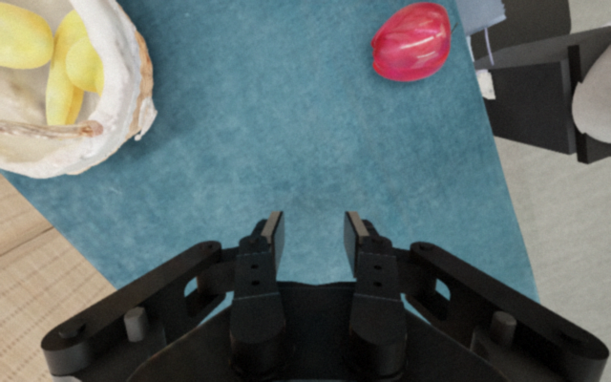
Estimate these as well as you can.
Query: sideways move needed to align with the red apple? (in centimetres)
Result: 9.9 centimetres right
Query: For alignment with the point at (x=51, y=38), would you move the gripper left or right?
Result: Left
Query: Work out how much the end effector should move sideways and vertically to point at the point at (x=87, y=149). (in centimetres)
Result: 24.6 centimetres left / 3.1 centimetres up
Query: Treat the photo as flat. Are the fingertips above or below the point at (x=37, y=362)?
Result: Above
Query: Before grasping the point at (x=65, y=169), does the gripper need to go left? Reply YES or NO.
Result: YES
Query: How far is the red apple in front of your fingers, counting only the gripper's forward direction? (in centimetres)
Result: Approximately 17.8 centimetres
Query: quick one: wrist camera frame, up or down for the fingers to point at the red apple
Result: Up
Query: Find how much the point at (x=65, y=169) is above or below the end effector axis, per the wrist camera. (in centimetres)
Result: 0.7 centimetres up
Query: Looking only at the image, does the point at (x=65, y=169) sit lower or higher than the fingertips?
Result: Higher
